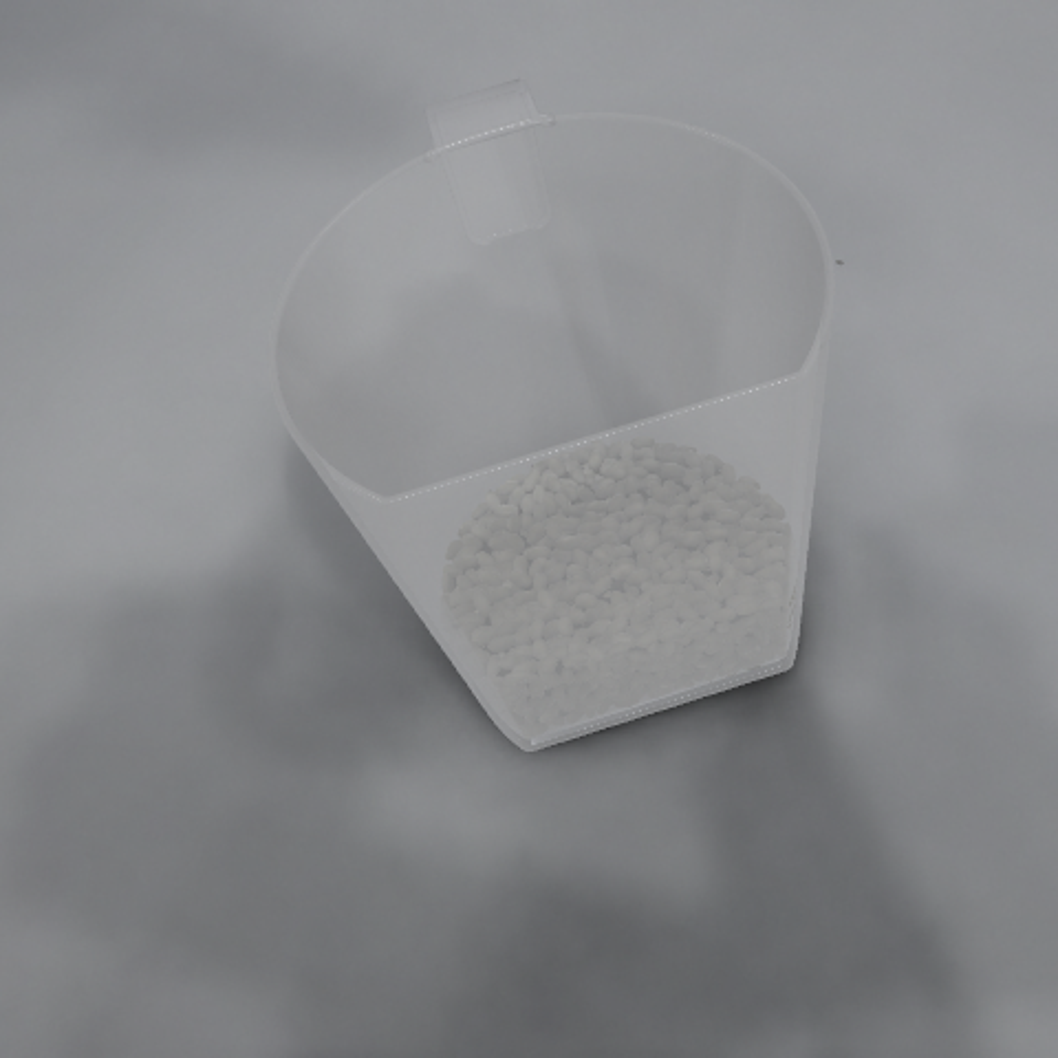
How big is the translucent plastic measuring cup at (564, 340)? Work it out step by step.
Physical size ~ 9.7 cm
Edges: (428, 147), (793, 663)
Size in pixels = sqrt((793 - 428)**2 + (663 - 147)**2) = 632 px
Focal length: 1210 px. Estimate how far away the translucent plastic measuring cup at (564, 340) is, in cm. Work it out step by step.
Distance from the camera = focal length * physical size / size in pixels = 1210 * 9.7 / 632 = 18.6 cm
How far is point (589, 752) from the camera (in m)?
0.202
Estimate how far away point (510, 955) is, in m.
0.184
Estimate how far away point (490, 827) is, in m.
0.196
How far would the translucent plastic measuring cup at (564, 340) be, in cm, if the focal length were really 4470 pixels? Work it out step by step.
Distance from the camera = focal length * physical size / size in pixels = 4470 * 9.7 / 632 = 68.6 cm
